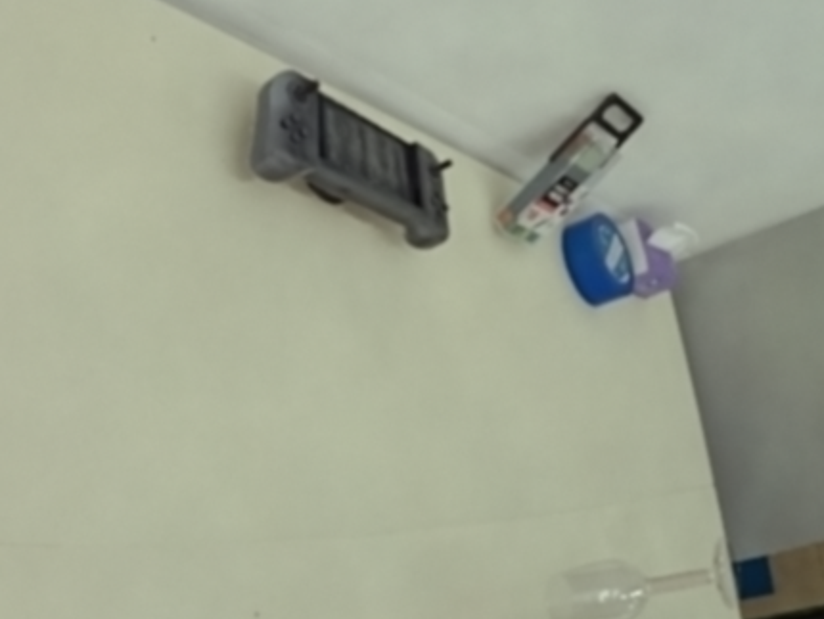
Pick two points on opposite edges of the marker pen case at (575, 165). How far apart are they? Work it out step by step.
True size ≈ 20.1 cm
Opposite edges: (505, 235), (634, 107)
Size in pixels = √((634 − 505)² + (235 − 107)²) = 182 px
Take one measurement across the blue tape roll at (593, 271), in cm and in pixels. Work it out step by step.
True size ≈ 11.6 cm
Opposite edges: (582, 218), (612, 302)
Size in pixels = √((612 − 582)² + (302 − 218)²) = 89 px
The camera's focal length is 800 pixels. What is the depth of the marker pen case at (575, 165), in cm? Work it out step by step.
Distance = focal length × true size ÷ size in pixels = 800 × 20.1 ÷ 182 = 88.4 cm
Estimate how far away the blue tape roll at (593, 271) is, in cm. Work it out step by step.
Distance = focal length × true size ÷ size in pixels = 800 × 11.6 ÷ 89 = 104.3 cm
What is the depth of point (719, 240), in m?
1.330
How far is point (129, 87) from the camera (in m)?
0.534
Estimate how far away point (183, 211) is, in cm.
53.4
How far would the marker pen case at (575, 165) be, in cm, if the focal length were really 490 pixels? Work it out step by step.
Distance = focal length × true size ÷ size in pixels = 490 × 20.1 ÷ 182 = 54.1 cm
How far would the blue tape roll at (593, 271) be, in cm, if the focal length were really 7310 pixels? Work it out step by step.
Distance = focal length × true size ÷ size in pixels = 7310 × 11.6 ÷ 89 = 952.8 cm
